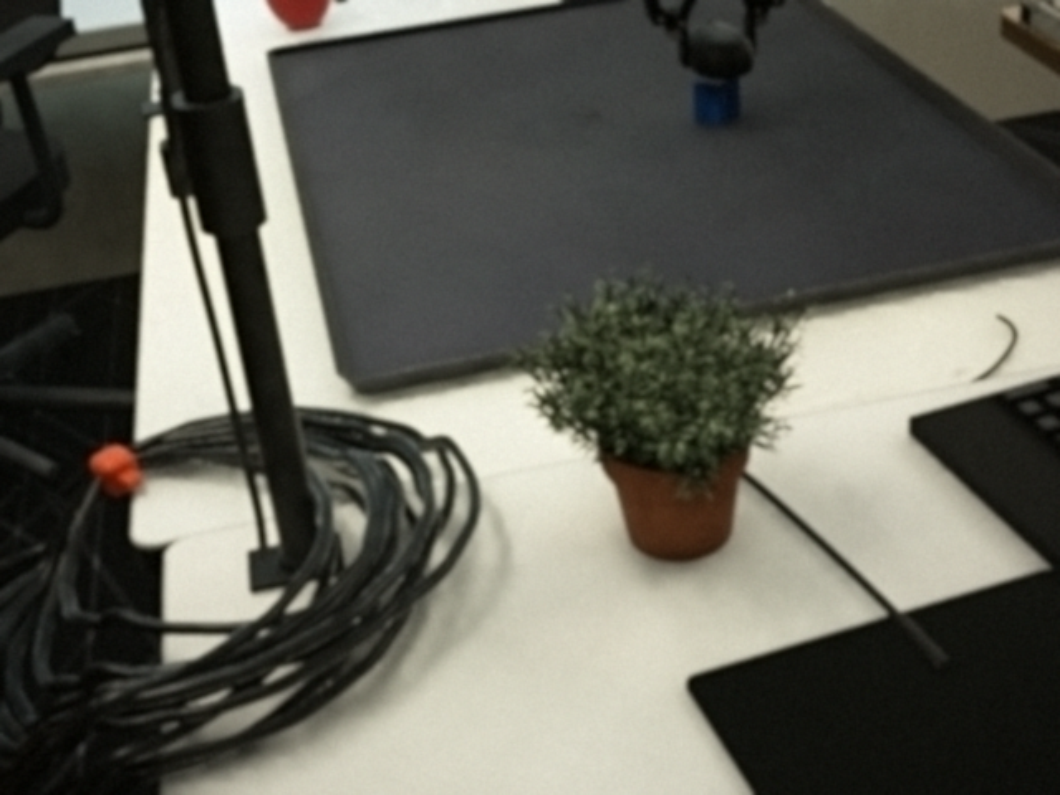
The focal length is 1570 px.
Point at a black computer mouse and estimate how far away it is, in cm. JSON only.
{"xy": [708, 57], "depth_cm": 140.8}
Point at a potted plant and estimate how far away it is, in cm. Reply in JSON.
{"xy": [671, 454], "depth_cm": 81.6}
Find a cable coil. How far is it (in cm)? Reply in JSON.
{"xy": [340, 602], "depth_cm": 83.8}
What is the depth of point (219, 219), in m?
0.80
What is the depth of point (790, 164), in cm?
137.7
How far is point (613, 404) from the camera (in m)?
0.83
